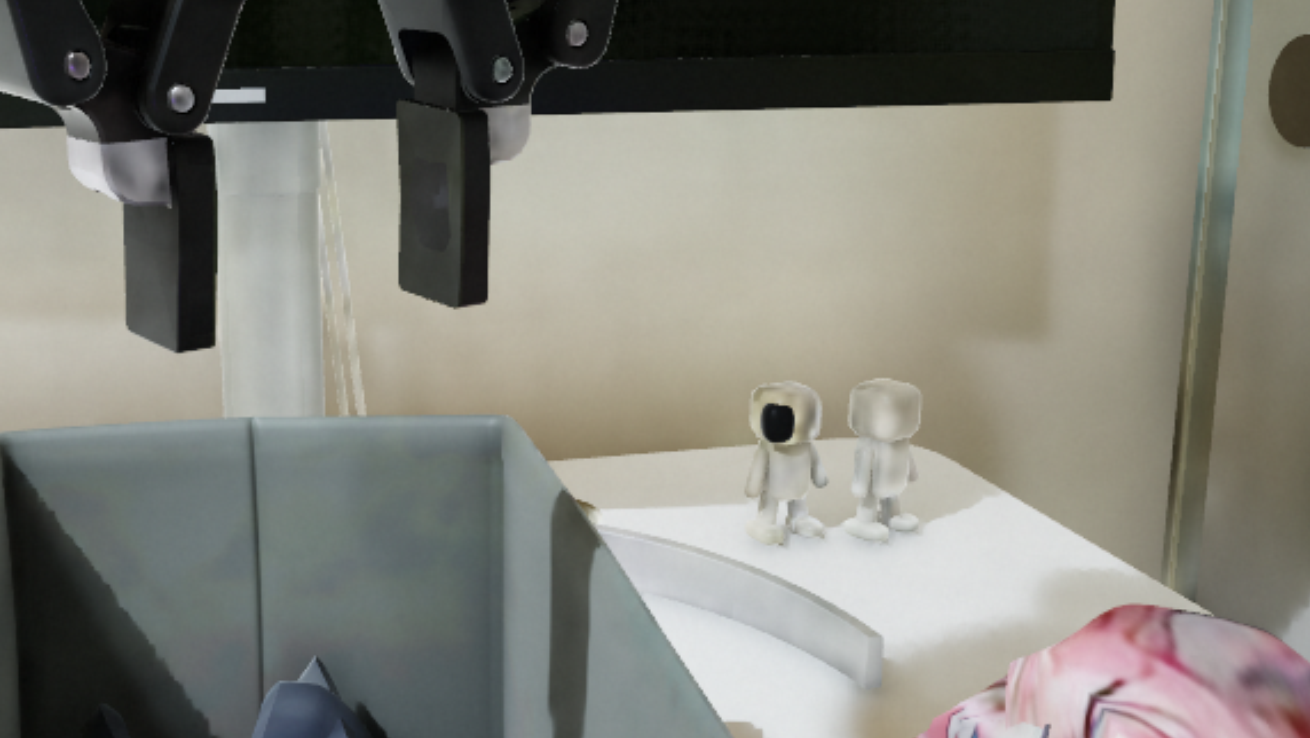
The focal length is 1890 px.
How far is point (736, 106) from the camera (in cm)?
65.9
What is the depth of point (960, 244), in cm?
96.4
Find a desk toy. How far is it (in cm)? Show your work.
Location: (889, 432)
Endpoints: (880, 540), (883, 378)
Apparent size = sqrt((883 - 880)^2 + (540 - 378)^2) = 162 px
Real size: about 6.8 cm
Distance from the camera = focal length * real size / apparent size = 1890 * 6.8 / 162 = 79.3 cm
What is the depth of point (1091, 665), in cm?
34.4
